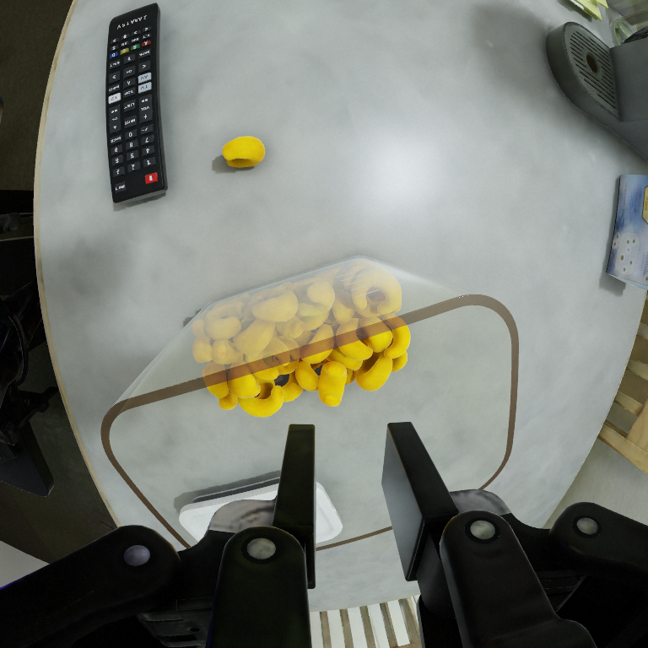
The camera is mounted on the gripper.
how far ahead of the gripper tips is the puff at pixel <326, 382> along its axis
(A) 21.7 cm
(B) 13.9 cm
B
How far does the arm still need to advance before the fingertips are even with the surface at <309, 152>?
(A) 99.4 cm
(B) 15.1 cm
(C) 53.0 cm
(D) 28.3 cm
B
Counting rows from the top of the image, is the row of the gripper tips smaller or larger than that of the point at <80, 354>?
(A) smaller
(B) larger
B
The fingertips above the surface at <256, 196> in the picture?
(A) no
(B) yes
A
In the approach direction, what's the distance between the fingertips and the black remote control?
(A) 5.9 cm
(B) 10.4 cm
B
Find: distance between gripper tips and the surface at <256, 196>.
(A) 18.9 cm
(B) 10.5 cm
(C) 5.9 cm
A
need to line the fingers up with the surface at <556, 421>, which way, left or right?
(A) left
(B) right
B
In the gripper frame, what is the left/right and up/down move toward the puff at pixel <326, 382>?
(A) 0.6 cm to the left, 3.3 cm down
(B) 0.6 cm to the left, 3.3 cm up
A
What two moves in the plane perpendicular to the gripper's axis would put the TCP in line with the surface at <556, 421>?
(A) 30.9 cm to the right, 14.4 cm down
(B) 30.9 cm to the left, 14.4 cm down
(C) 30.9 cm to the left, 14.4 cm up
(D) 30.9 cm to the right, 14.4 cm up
A
